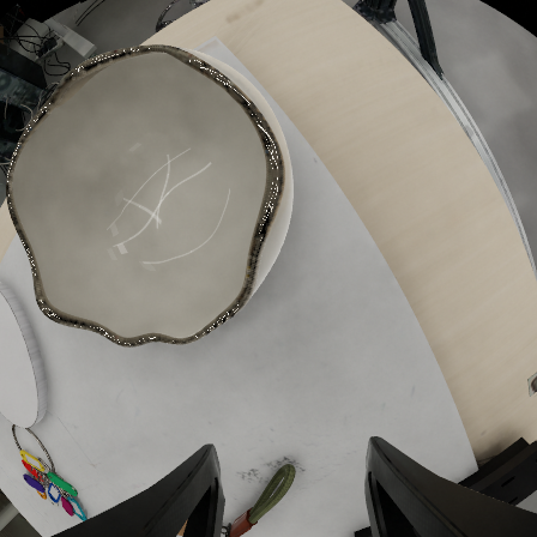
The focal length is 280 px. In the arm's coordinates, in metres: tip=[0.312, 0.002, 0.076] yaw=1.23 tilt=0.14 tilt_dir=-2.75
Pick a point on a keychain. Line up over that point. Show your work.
Keychain: at (263, 501)
Spot straight below the gripper: (300, 364)
Offset right in the image: about -0.032 m
Offset up in the image: about -0.115 m
Image right, in the arm's axes = (cos(yaw), sin(yaw)) = (cos(1.23), sin(1.23)) = (0.334, 0.942)
Image up, in the arm's axes = (-sin(yaw), cos(yaw)) = (-0.942, 0.334)
Move = offset right * image right + offset up * image up = -0.032 * (0.334, 0.942) + (-0.115) * (-0.942, 0.334) = (0.098, -0.069) m
New position = tip + move = (0.312, 0.002) + (0.098, -0.069) = (0.410, -0.067) m
Distance to move = sqrt(0.098^2 + (-0.069)^2) = 0.120 m
Lined up already (within 0.02 m)? 0.120 >= 0.02, so no
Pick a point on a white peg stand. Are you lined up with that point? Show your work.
White peg stand: at (0, 372)
Spot straight below the gripper: (300, 364)
Offset right in the image: about -0.320 m
Offset up in the image: about -0.021 m
Image right, in the arm's axes = (cos(yaw), sin(yaw)) = (cos(1.23), sin(1.23)) = (0.334, 0.942)
Image up, in the arm's axes = (-sin(yaw), cos(yaw)) = (-0.942, 0.334)
Move = offset right * image right + offset up * image up = -0.320 * (0.334, 0.942) + (-0.021) * (-0.942, 0.334) = (-0.087, -0.308) m
New position = tip + move = (0.312, 0.002) + (-0.087, -0.308) = (0.225, -0.306) m
Distance to move = sqrt((-0.087)^2 + (-0.308)^2) = 0.320 m
Lined up (within 0.02 m)? 0.320 >= 0.02, so no
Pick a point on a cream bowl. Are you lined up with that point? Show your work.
Cream bowl: at (168, 150)
Spot straight below the gripper: (300, 364)
Offset right in the image: about -0.074 m
Offset up in the image: about 0.138 m
Image right, in the arm's axes = (cos(yaw), sin(yaw)) = (cos(1.23), sin(1.23)) = (0.334, 0.942)
Image up, in the arm's axes = (-sin(yaw), cos(yaw)) = (-0.942, 0.334)
Move = offset right * image right + offset up * image up = -0.074 * (0.334, 0.942) + 0.138 * (-0.942, 0.334) = (-0.155, -0.024) m
New position = tip + move = (0.312, 0.002) + (-0.155, -0.024) = (0.157, -0.022) m
Distance to move = sqrt((-0.155)^2 + (-0.024)^2) = 0.157 m
Lined up (within 0.02 m)? 0.157 >= 0.02, so no
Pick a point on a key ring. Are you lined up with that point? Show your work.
Key ring: at (58, 483)
Spot straight below the gripper: (300, 364)
Offset right in the image: about -0.307 m
Offset up in the image: about -0.178 m
Image right, in the arm's axes = (cos(yaw), sin(yaw)) = (cos(1.23), sin(1.23)) = (0.334, 0.942)
Image up, in the arm's axes = (-sin(yaw), cos(yaw)) = (-0.942, 0.334)
Move = offset right * image right + offset up * image up = -0.307 * (0.334, 0.942) + (-0.178) * (-0.942, 0.334) = (0.065, -0.349) m
New position = tip + move = (0.312, 0.002) + (0.065, -0.349) = (0.377, -0.347) m
Distance to move = sqrt(0.065^2 + (-0.349)^2) = 0.355 m
Lined up (within 0.02 m)? 0.355 >= 0.02, so no
